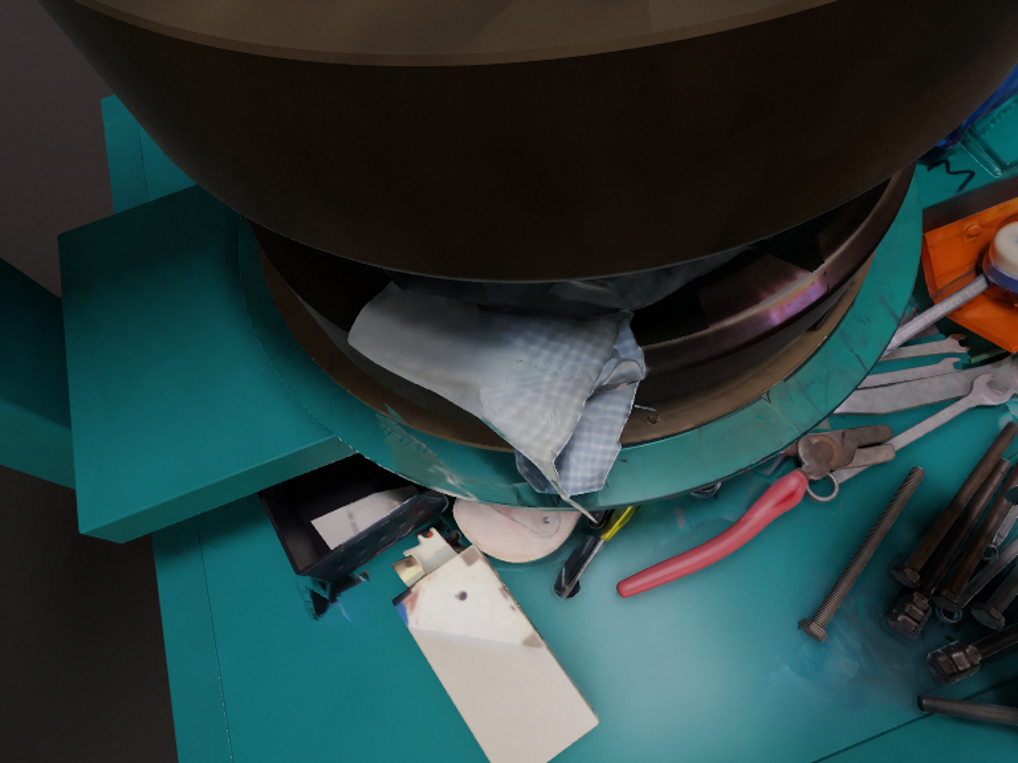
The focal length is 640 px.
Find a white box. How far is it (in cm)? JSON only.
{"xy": [524, 694], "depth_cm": 38.6}
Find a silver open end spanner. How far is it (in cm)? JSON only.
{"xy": [1006, 368], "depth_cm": 48.8}
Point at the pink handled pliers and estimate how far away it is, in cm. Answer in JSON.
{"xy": [819, 448], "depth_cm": 46.9}
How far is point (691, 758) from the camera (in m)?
0.415
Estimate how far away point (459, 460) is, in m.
0.374
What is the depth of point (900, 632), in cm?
42.8
